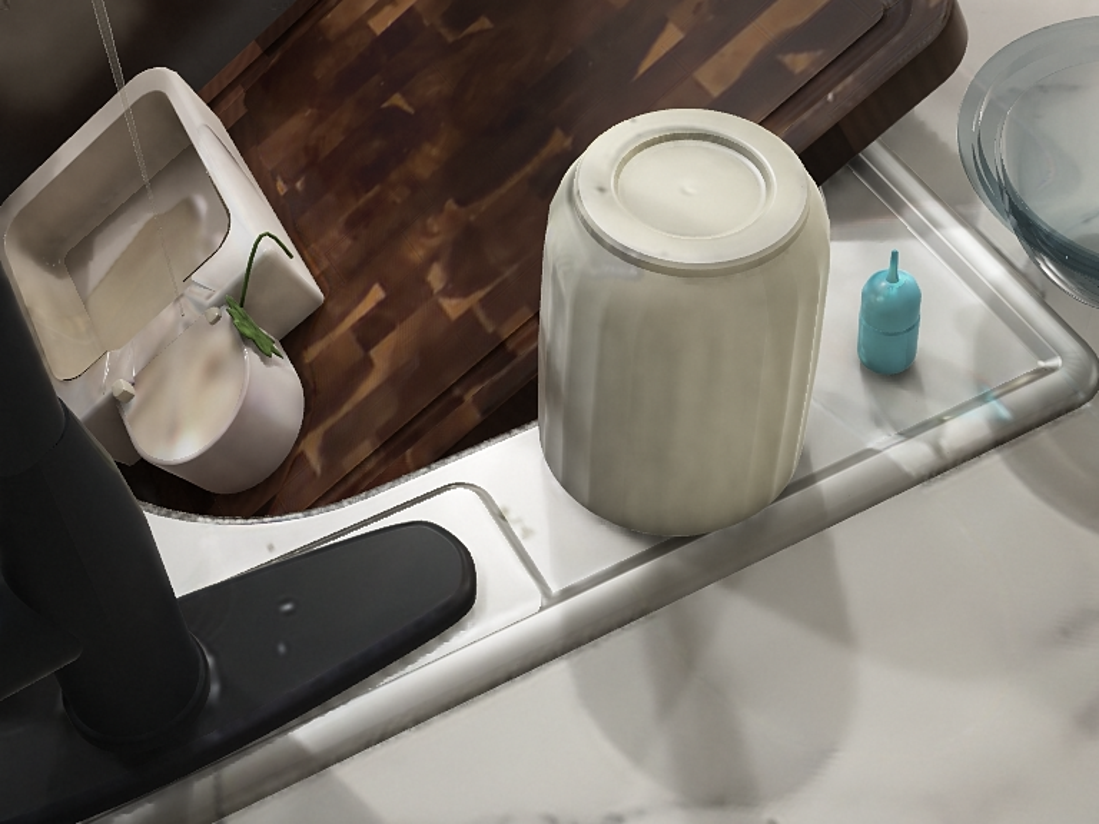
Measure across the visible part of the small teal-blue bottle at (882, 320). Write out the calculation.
Physical span ≈ 2.5 cm
Endpoints: (858, 319), (919, 323)
Apparent span = sqrt((919 - 858)^2 + (323 - 319)^2) = 61 px
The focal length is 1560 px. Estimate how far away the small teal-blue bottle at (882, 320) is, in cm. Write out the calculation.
Depth = focal length * physical span / apparent span = 1560 * 2.5 / 61 = 63.9 cm
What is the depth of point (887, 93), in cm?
69.9
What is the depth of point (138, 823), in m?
0.531
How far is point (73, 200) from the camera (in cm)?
88.0
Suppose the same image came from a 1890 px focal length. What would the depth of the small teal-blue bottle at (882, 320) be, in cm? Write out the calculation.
Depth = focal length * physical span / apparent span = 1890 * 2.5 / 61 = 77.5 cm
